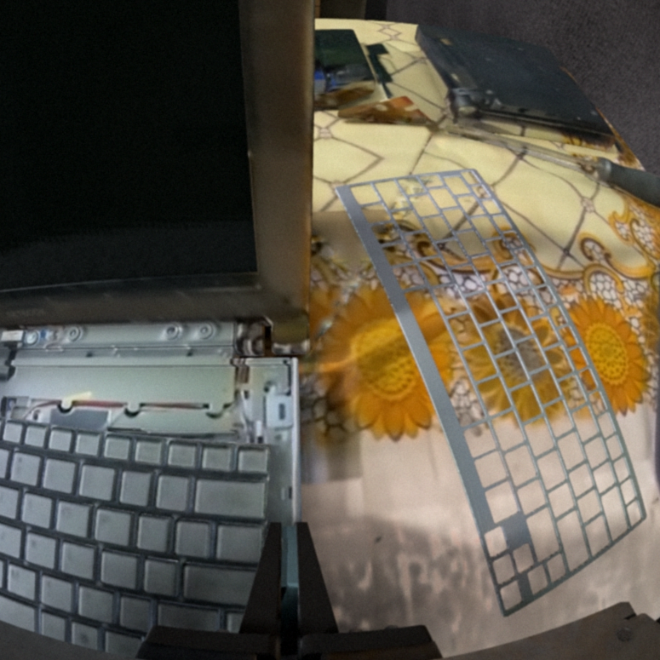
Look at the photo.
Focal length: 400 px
nearer the camera, point (492, 570) or the black laptop at (542, 109) ... Point (492, 570).
camera range to point (173, 312) ... 16.1 cm.
sensor-to-point (126, 589) distance ... 11.5 cm.
point (246, 548)/point (114, 111) farther from lens ... Point (246, 548).
